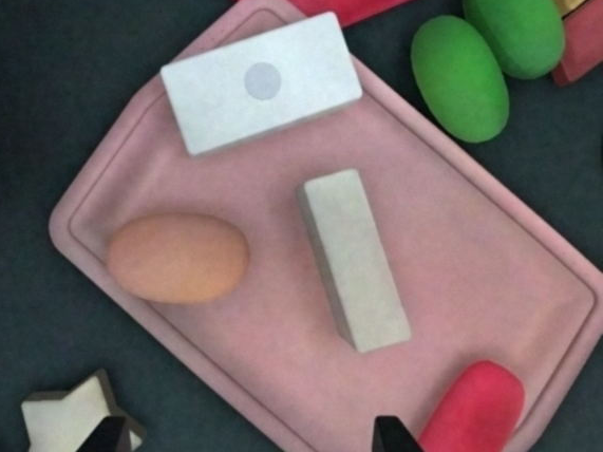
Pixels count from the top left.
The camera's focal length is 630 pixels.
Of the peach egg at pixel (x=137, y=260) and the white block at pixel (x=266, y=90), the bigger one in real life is the white block.
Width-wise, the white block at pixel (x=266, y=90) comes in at 4cm.
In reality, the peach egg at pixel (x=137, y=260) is 4cm wide.
